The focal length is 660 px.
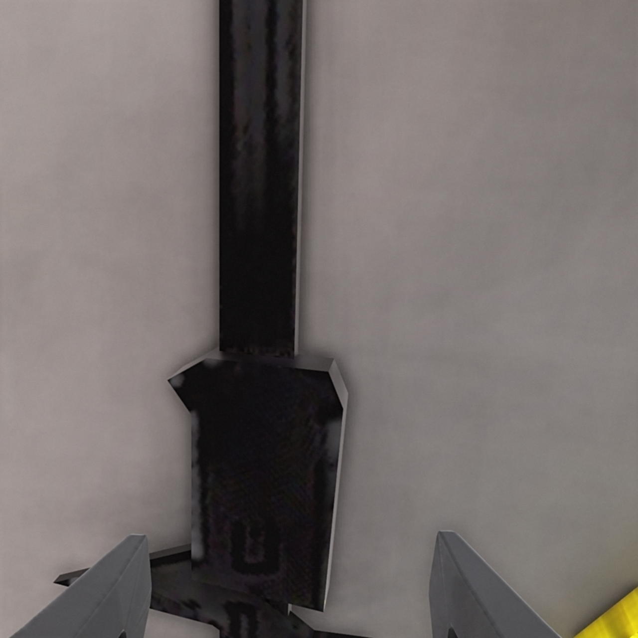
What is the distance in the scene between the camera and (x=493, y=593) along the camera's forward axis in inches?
3.42

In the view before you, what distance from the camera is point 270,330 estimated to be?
0.129 m

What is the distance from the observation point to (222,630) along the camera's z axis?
5.62 inches

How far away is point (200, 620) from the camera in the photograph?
0.469 feet

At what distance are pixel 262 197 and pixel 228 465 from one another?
0.174ft

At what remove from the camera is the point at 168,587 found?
142mm

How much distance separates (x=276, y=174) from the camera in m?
0.124

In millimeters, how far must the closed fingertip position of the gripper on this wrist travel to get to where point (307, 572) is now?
24

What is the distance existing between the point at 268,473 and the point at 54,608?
0.053 metres

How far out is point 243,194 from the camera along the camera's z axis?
0.411 feet

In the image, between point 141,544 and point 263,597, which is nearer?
point 141,544

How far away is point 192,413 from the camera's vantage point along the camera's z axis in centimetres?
13.0

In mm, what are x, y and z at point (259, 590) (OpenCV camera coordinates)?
(-12, 56, 136)

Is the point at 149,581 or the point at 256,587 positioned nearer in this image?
the point at 149,581

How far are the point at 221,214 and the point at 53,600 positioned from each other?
2.82 inches

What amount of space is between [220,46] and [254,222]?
32 millimetres

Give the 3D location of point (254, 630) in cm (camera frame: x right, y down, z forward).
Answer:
(-1.4, 6.7, 14.1)

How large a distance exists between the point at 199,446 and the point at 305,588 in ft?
0.120

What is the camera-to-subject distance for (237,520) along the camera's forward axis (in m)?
0.133

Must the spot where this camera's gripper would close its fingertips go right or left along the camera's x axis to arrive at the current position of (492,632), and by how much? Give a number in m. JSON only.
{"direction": "right", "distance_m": 0.026}

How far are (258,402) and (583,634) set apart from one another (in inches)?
3.40

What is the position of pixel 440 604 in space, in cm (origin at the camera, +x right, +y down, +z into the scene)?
(1.9, 4.6, 10.5)

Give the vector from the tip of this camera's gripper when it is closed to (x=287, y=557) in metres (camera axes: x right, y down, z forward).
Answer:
(-0.002, 0.007, 0.021)

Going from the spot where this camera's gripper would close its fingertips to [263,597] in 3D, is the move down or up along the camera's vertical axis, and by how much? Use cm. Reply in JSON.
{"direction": "down", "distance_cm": 1.8}
